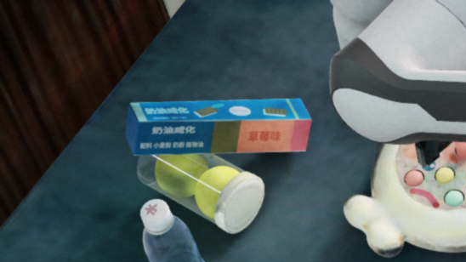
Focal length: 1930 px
> Would a 0.1 ft slot accommodate the cookie box at (201, 120) widthwise?
No
> Work out how long the cookie box at (201, 120) is.
0.7 ft
> Let me know the depth of the cookie box at (201, 120).
7.4 ft
